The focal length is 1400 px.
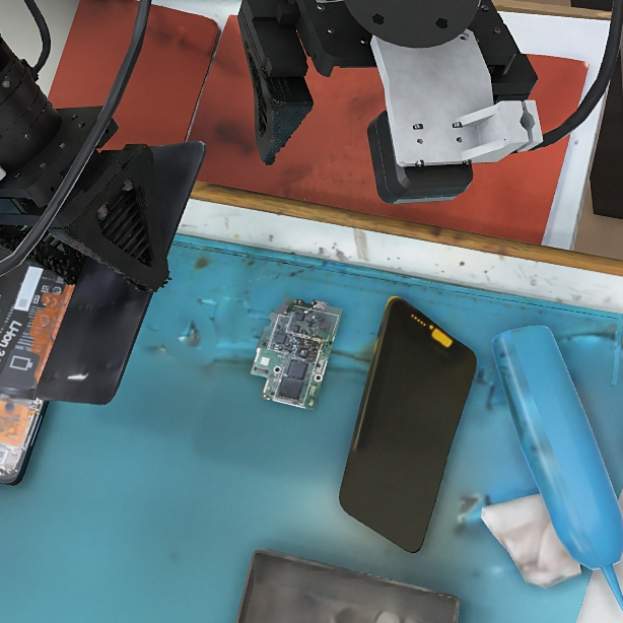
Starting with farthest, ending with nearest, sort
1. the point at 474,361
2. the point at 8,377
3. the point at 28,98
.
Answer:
the point at 8,377, the point at 474,361, the point at 28,98

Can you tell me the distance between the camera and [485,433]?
2.686 feet

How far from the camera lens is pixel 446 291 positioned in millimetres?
853

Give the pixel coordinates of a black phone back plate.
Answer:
(112,314)

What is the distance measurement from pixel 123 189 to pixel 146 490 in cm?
21.4

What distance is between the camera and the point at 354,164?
947 mm

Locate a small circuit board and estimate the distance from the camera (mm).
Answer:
(298, 327), 863 mm

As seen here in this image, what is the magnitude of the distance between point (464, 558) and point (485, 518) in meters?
0.03

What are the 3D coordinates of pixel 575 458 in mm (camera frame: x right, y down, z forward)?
(143, 79, 766)

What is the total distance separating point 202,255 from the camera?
2.947ft

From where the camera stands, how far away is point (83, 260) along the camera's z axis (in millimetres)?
823

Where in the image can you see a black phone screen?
(415, 391)

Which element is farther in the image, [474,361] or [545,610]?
[474,361]

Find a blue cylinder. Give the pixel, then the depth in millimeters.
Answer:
(562,429), 772 millimeters

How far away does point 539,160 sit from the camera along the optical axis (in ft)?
3.00

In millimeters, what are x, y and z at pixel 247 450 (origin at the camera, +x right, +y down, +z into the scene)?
(-39, 84, 848)

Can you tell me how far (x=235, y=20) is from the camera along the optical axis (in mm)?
1006

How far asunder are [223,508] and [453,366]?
16.1 centimetres

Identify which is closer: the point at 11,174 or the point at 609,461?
the point at 11,174

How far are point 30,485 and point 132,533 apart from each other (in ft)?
0.25

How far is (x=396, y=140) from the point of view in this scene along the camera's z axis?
0.62m
